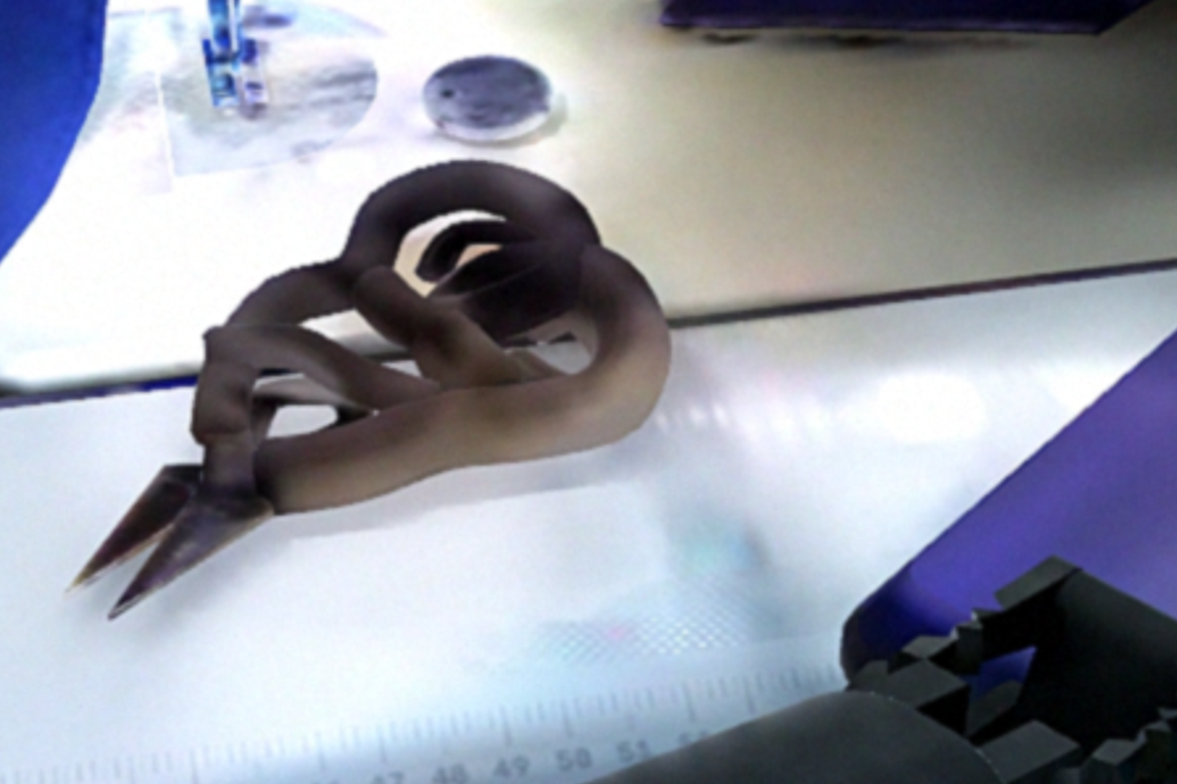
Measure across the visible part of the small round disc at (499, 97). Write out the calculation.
Real size ≈ 2.6 cm
Opposite edges: (421, 97), (554, 97)
Apparent size = 554 - 421 = 133 px
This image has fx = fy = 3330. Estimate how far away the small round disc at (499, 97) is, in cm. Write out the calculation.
Distance = focal length * real size / apparent size = 3330 * 2.6 / 133 = 65.1 cm
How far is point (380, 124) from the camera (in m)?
0.657
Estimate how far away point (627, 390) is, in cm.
57.4
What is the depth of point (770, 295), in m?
0.614
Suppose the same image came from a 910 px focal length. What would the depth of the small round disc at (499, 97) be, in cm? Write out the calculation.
Distance = focal length * real size / apparent size = 910 * 2.6 / 133 = 17.8 cm
